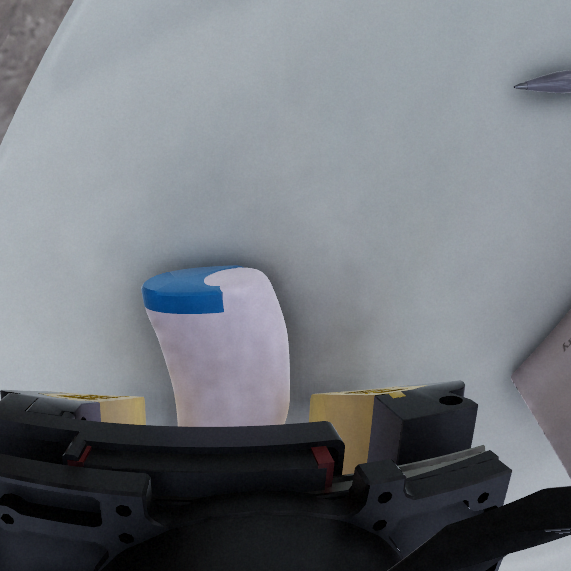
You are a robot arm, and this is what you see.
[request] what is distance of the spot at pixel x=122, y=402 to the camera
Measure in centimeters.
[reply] 12.3 centimeters
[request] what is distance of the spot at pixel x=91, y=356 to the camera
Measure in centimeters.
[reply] 17.6 centimeters
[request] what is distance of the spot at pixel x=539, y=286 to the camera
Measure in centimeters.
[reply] 16.1 centimeters
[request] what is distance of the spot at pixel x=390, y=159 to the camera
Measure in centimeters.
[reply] 14.4 centimeters
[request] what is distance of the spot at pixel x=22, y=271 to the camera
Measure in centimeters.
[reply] 16.3 centimeters
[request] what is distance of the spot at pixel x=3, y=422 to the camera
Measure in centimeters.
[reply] 7.2 centimeters
